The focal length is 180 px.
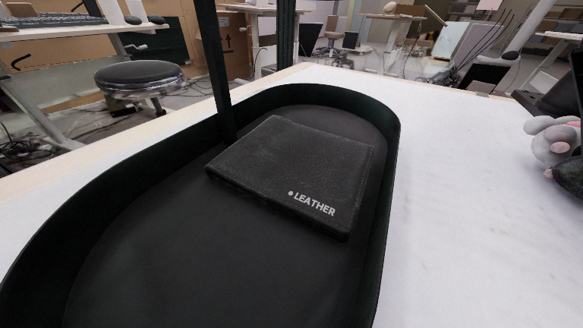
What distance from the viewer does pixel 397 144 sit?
5.77 inches

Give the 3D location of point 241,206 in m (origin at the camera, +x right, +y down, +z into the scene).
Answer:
(-0.035, 0.029, 0.126)

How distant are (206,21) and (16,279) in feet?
0.48

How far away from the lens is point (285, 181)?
12.8 centimetres

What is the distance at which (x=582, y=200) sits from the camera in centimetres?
14.7

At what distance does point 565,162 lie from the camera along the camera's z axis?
14.6 centimetres

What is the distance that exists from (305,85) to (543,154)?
24.8 cm

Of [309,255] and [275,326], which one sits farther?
[309,255]

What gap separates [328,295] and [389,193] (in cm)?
6.6

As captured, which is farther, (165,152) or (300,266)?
(165,152)

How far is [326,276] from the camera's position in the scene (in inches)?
3.77

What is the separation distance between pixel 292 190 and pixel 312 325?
6.9 cm

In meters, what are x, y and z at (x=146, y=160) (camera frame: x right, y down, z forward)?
(-0.099, -0.002, 0.122)

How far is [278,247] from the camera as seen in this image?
106mm

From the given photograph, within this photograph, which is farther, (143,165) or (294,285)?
(143,165)

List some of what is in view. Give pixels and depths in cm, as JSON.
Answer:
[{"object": "black wallet", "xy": [263, 162], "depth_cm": 14.0}]

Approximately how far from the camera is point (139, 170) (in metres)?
0.12

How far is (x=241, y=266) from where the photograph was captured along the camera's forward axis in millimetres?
98
